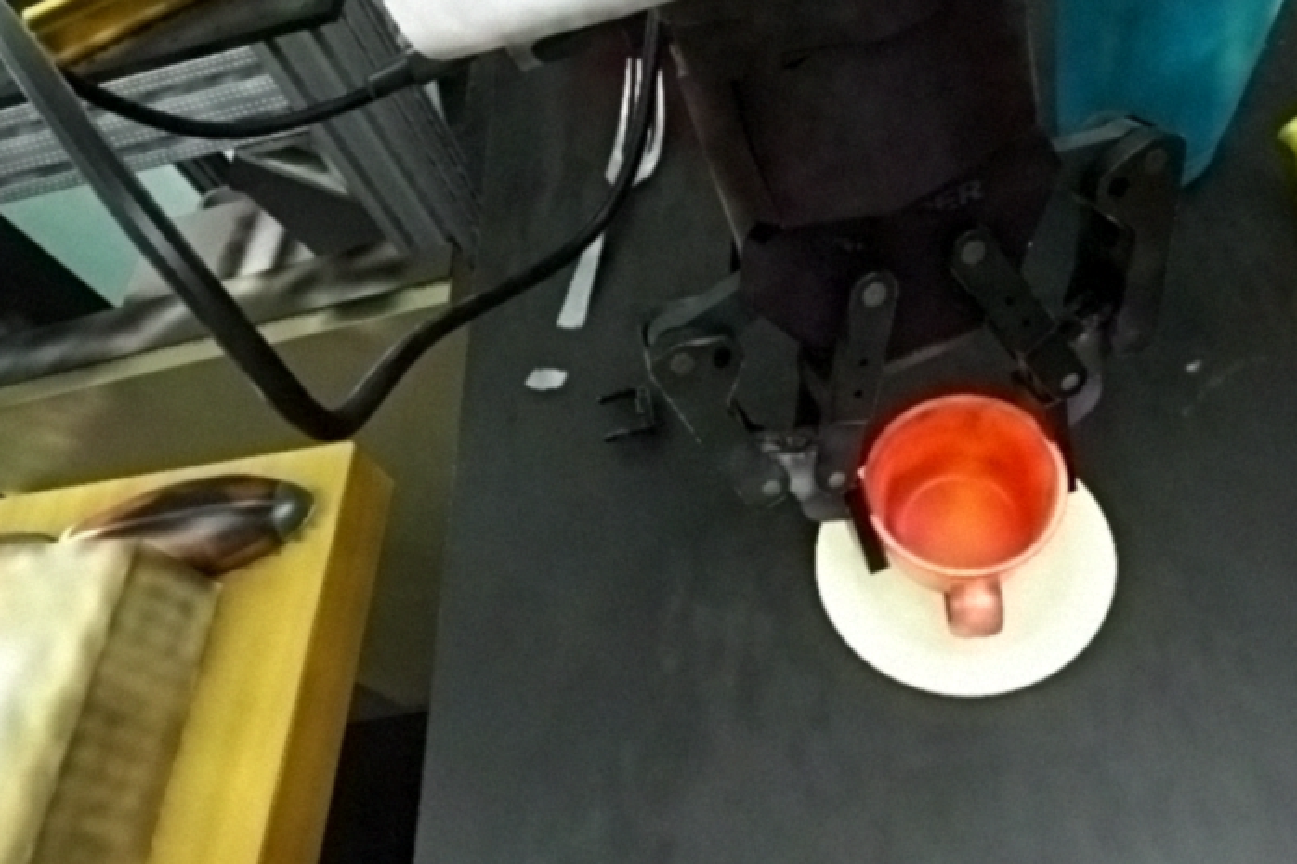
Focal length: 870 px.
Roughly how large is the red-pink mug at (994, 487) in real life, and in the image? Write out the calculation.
True size ≈ 5.8 cm
Endpoints: (897, 565), (1052, 442)
Apparent size = √((1052 - 897)² + (565 - 442)²) = 198 px
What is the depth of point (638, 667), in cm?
30.5
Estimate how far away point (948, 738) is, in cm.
27.0
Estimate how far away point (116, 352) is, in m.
0.581
